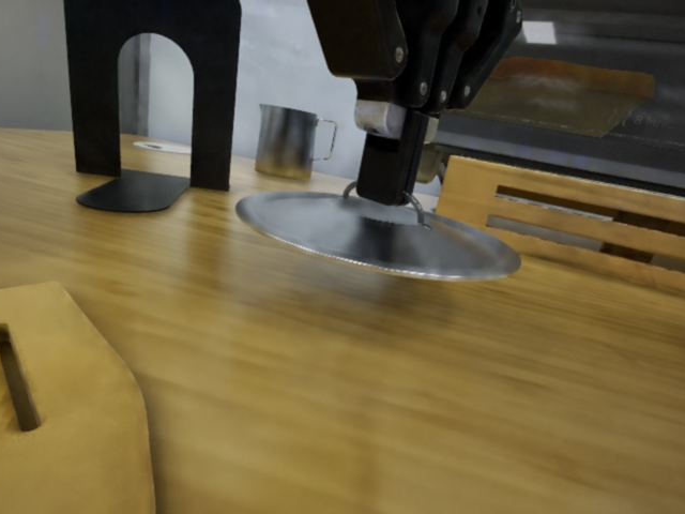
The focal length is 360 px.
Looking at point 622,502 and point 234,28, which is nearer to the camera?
point 622,502

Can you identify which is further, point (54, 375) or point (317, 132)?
point (317, 132)

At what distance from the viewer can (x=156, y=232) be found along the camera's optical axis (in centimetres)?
19.4

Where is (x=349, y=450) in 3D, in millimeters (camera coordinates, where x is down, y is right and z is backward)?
(45, 2, -82)

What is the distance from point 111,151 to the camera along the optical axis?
0.952 ft

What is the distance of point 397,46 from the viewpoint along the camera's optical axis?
0.112 meters

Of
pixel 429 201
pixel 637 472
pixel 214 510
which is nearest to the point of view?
pixel 214 510

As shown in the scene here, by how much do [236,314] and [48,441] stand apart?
69mm

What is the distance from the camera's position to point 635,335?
175mm

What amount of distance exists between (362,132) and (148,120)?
405mm

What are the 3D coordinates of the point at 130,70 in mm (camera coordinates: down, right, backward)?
(-332, -378, -637)

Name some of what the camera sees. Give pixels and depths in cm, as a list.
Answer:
- milk pitcher [279, 138]: 44.1 cm
- wooden slotted box [651, 222]: 26.3 cm
- metal bookend [89, 43]: 26.1 cm
- silver pot lid [282, 220]: 13.6 cm

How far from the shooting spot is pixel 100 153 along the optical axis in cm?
28.9

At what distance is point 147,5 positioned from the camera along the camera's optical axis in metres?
0.260

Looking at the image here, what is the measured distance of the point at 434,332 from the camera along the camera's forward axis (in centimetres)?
14.3

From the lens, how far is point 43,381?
7.7cm

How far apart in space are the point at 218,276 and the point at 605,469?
0.477 feet

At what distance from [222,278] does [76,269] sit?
54mm
